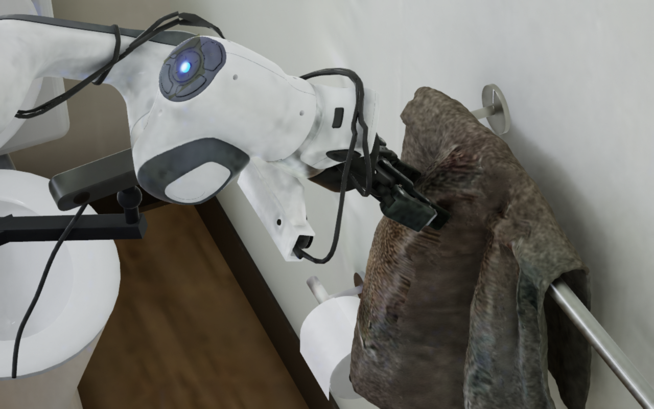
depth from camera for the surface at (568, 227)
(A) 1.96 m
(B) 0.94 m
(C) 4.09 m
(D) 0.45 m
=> A
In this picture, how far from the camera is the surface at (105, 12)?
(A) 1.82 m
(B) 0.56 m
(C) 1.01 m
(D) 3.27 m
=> D
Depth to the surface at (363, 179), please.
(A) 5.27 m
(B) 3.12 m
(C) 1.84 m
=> C
